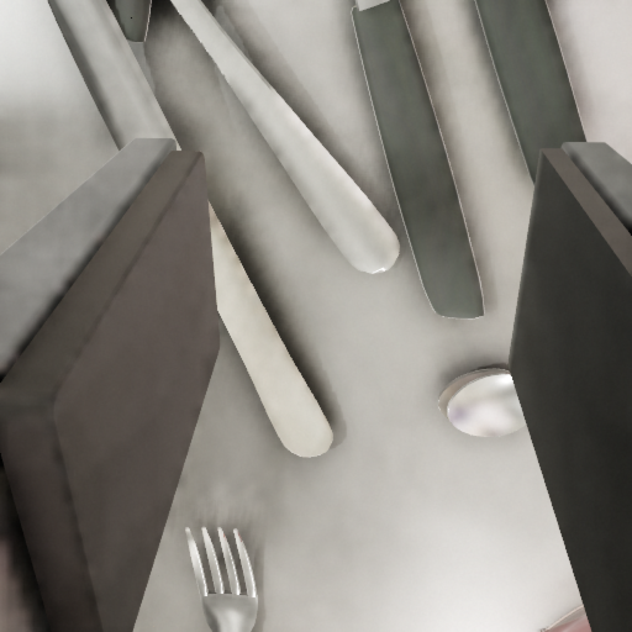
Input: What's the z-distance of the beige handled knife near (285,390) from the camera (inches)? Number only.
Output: 9.5
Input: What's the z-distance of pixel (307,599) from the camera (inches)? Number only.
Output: 11.7
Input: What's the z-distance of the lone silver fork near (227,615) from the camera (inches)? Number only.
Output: 11.8
